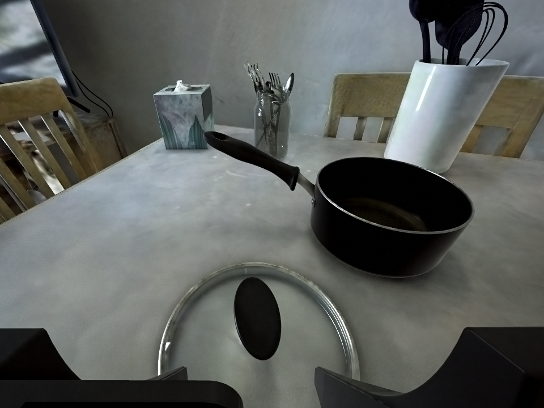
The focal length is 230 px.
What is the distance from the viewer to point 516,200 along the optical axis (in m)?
0.438

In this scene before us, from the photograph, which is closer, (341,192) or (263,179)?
(341,192)

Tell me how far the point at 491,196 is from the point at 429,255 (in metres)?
0.282

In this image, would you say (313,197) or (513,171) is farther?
(513,171)

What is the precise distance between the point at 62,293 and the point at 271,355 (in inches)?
9.85

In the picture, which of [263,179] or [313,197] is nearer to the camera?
[313,197]

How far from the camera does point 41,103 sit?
2.071ft

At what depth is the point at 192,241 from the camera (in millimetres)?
314

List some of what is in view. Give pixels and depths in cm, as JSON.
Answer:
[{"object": "black whisk", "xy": [458, 21], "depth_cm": 37.0}, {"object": "clear glass cutlery jar", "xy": [270, 139], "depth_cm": 49.2}, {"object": "black pot", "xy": [403, 239], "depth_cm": 24.4}]

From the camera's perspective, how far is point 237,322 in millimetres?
172

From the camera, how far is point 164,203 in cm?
37.8

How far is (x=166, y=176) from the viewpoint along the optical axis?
451 mm

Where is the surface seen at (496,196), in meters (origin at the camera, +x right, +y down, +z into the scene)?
(0.366, -0.013, 0.447)

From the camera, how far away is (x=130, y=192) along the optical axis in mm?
398

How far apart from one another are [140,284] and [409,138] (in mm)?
504

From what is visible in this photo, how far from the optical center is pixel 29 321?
207mm

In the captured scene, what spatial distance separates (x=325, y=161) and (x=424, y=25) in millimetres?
281

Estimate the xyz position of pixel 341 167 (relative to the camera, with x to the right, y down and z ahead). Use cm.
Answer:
(9.8, -5.5, 36.7)
